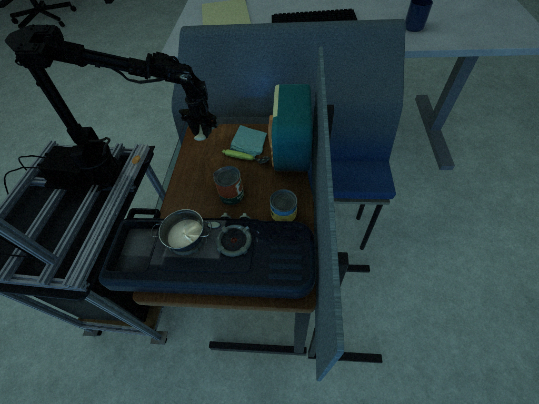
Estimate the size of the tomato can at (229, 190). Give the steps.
Actual size ≈ 10.4 cm
Opposite edges: (224, 166), (232, 205)
Size in pixels = √((232 − 224)² + (205 − 166)²) = 40 px
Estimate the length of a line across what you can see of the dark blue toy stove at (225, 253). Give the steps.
Actual size ≈ 47.2 cm
Opposite edges: (110, 248), (315, 257)
Size in pixels = √((315 − 110)² + (257 − 248)²) = 205 px
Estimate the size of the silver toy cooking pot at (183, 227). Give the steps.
Actual size ≈ 10.0 cm
Opposite edges: (163, 245), (199, 215)
Size in pixels = √((199 − 163)² + (245 − 215)²) = 47 px
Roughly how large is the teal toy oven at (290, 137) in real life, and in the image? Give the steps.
Actual size ≈ 24.0 cm
Opposite edges: (290, 84), (290, 171)
Size in pixels = 171 − 84 = 87 px
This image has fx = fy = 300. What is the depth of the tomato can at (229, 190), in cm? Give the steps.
Distance from the camera = focal length × actual size ÷ size in pixels = 300 × 10.4 ÷ 40 = 78.0 cm
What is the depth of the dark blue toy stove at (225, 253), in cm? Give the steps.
Distance from the camera = focal length × actual size ÷ size in pixels = 300 × 47.2 ÷ 205 = 69.1 cm
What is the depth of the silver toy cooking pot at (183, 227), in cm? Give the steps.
Distance from the camera = focal length × actual size ÷ size in pixels = 300 × 10.0 ÷ 47 = 63.8 cm
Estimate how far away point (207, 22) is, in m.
1.337
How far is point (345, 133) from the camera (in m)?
1.056
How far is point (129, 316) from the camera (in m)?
0.962
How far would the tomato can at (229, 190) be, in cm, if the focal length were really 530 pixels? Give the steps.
Distance from the camera = focal length × actual size ÷ size in pixels = 530 × 10.4 ÷ 40 = 137.8 cm
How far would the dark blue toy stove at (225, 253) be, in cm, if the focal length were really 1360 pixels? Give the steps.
Distance from the camera = focal length × actual size ÷ size in pixels = 1360 × 47.2 ÷ 205 = 313.1 cm
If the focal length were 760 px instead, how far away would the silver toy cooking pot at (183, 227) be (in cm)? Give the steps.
Distance from the camera = focal length × actual size ÷ size in pixels = 760 × 10.0 ÷ 47 = 161.7 cm
